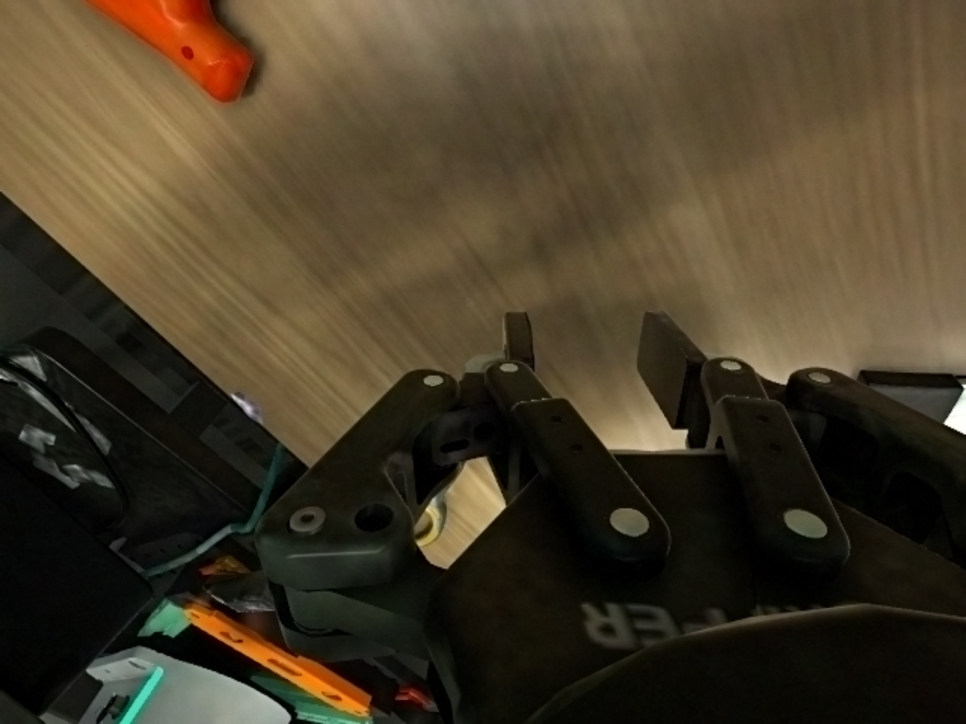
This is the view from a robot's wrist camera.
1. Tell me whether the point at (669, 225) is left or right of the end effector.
Right.
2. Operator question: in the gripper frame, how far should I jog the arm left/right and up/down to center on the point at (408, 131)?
Left: 6.1 cm, up: 5.8 cm.
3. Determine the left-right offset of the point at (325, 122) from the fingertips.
Left: 9.4 cm.
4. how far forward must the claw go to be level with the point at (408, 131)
~5.8 cm.
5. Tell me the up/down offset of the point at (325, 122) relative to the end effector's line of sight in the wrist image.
Up: 6.0 cm.
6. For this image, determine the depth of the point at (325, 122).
~20.0 cm.
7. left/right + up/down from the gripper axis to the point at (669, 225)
Right: 3.8 cm, up: 2.6 cm.
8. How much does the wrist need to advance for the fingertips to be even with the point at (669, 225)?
~4.1 cm.
